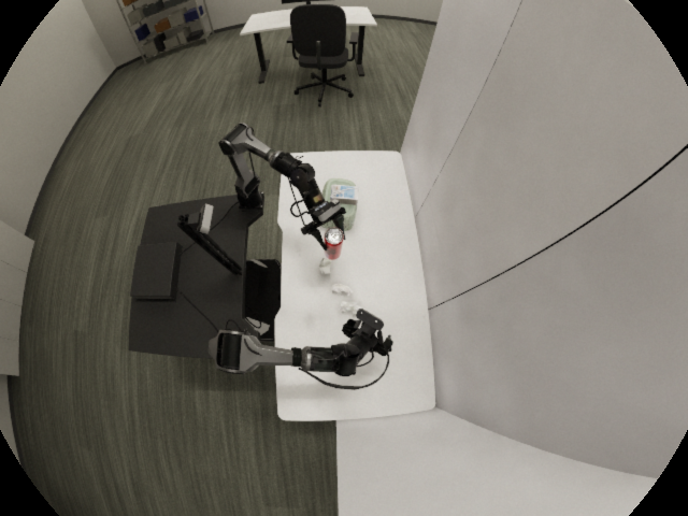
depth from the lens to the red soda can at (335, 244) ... 30 in.
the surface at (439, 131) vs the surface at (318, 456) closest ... The surface at (439, 131).
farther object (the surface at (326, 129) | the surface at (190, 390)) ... The surface at (326, 129).
